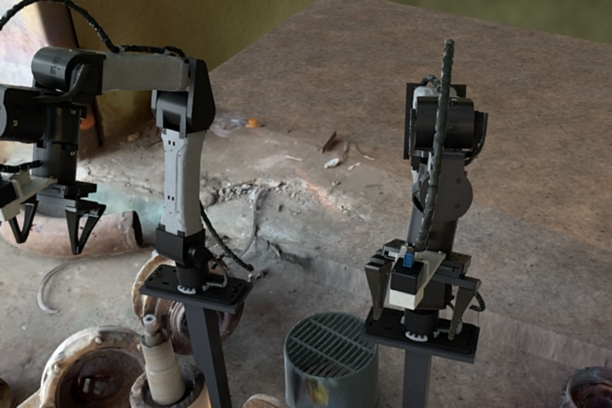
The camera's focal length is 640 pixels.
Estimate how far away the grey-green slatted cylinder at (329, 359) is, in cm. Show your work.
Real size ≈ 20.9 cm
Edges: (284, 359), (378, 359)
Size in pixels = 378 - 284 = 94 px
Distance from the camera = focal length * real size / size in pixels = 640 * 20.9 / 94 = 142.3 cm
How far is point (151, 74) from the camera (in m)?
0.998
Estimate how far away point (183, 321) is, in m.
1.508
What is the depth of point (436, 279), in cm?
74.4
